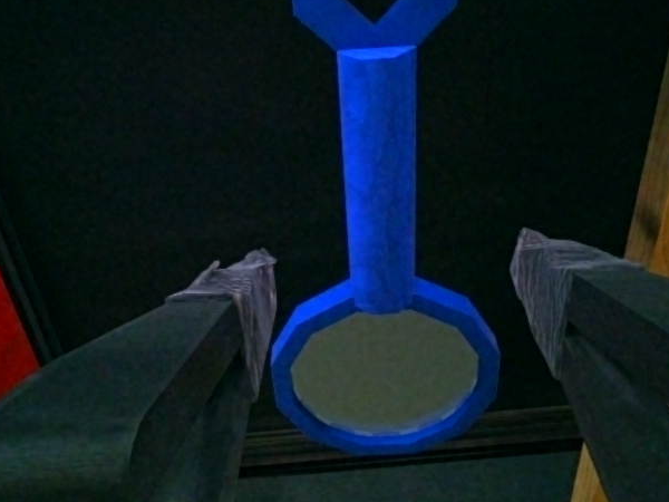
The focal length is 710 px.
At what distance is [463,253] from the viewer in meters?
0.369

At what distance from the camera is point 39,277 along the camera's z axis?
36.1 cm

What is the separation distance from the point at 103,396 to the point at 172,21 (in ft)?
0.785

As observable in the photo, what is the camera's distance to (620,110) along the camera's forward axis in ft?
1.073

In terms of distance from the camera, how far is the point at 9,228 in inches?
12.98

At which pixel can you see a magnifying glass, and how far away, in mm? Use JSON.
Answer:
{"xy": [401, 356], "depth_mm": 195}

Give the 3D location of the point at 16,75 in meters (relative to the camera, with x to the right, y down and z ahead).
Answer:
(-0.135, -0.074, 0.300)

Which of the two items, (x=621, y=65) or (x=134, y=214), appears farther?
(x=134, y=214)

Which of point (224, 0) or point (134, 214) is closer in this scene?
point (224, 0)

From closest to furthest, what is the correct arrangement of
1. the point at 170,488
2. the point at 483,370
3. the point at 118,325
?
the point at 170,488 < the point at 483,370 < the point at 118,325

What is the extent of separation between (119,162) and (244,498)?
209mm

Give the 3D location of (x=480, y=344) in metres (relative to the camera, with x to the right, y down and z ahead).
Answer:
(0.039, 0.025, 0.189)

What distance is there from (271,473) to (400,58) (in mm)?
331

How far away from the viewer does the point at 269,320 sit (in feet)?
0.472

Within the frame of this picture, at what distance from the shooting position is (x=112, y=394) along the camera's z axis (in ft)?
0.273

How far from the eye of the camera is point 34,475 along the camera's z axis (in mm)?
73

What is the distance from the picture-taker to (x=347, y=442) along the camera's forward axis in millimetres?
211

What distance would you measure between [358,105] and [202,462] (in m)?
0.076
